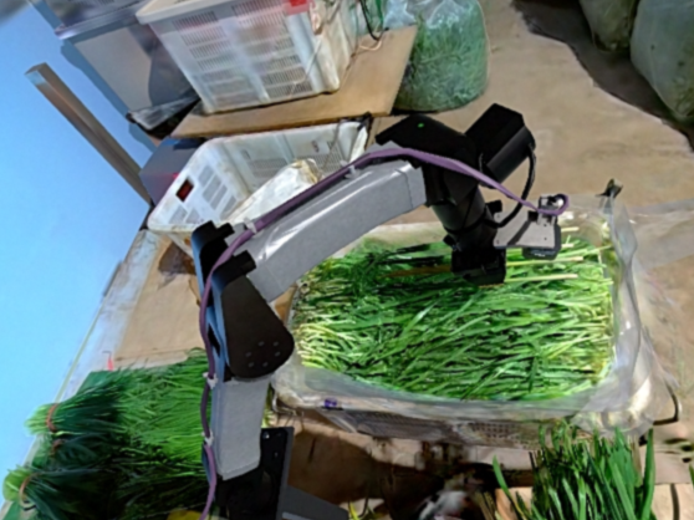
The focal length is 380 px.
Operator: need distance the surface at (208, 233) to the surface at (414, 189)
Give it in cm. Use a full sentence.
Robot: The actual distance between the surface at (208, 233) and the surface at (414, 189) is close to 18.8 centimetres.
Operator: Find the distance between the surface at (455, 388) and the camera. Give it in cm. Use a full sentence.
Robot: The camera sees the surface at (455, 388) at a depth of 58.9 centimetres.
Operator: What is the distance between the camera and the surface at (414, 189) in cm? Use a full sentence.
Robot: The estimated depth of the surface at (414, 189) from the camera is 36.1 centimetres.
Operator: What's the z-distance of the surface at (600, 35) from the camera in cm? Use a full sentence.
Robot: Relative to the camera, the surface at (600, 35) sits at a depth of 176.4 centimetres.
Operator: So how far is the surface at (532, 214) from the surface at (455, 388) in cm? Use a full sentence.
Robot: The surface at (532, 214) and the surface at (455, 388) are 29.7 centimetres apart.
Operator: how far is the surface at (236, 271) from the surface at (429, 357) in real life
Give it in cm. Use a full sentence.
Robot: The 3D distance between the surface at (429, 357) and the surface at (236, 271) comes to 42.8 centimetres.
Operator: Looking at this photo, what's the depth of the surface at (236, 271) in cm? Use a full sentence.
Robot: The distance from the camera to the surface at (236, 271) comes out to 30.7 centimetres.
Operator: So how far away from us is the surface at (532, 214) in this picture in cm? Use a full sentence.
Robot: The depth at the surface at (532, 214) is 46.6 centimetres.
